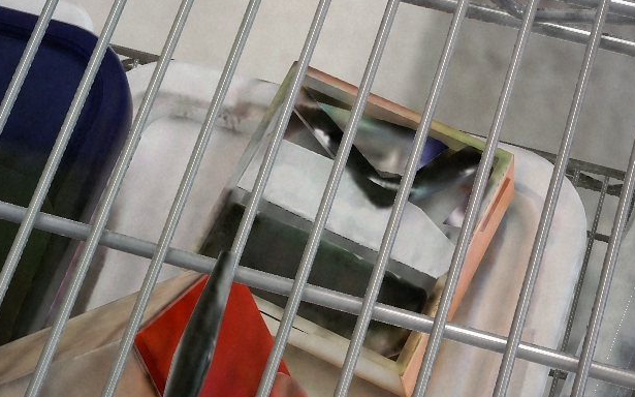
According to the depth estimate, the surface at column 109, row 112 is 884 mm from the camera.
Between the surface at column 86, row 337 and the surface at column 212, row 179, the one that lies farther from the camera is the surface at column 212, row 179.
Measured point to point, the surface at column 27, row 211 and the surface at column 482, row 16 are 159 mm apart.
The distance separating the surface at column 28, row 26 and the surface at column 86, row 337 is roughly 330 mm.
